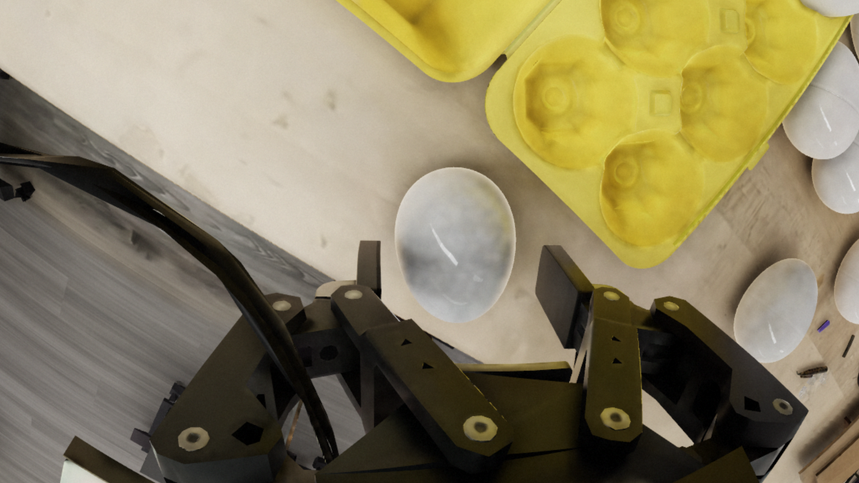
**Question:** Work out how the tool tip must move in its own frame to touch the yellow egg carton at pixel 687,89. No need to be exact.
**Answer:** right: 10 centimeters; up: 7 centimeters; forward: 2 centimeters

**Question:** the 3d offset from hand to the spot at 244,125 in hand frame
No need to be exact.
**Answer:** left: 8 centimeters; up: 5 centimeters; forward: 3 centimeters

